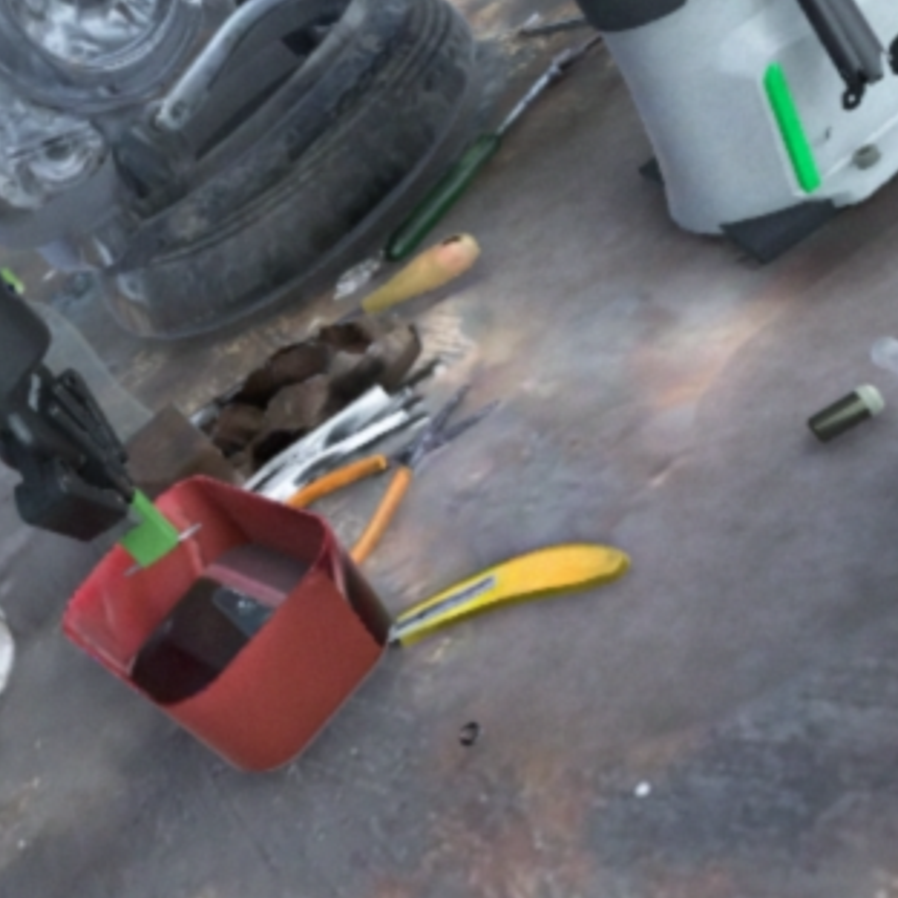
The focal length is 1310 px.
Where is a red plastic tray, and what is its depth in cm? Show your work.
Position in the image: (254, 726)
Edge pixels: (161, 710), (317, 515)
Size in the image = √((317 - 161)² + (710 - 515)²) = 250 px
Physical size ≈ 12.9 cm
Distance = focal length × physical size / size in the image = 1310 × 12.9 / 250 = 67.6 cm
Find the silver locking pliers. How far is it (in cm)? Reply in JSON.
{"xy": [292, 464], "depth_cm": 86.2}
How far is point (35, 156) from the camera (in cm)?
104.4
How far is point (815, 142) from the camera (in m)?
0.71
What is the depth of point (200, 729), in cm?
64.0
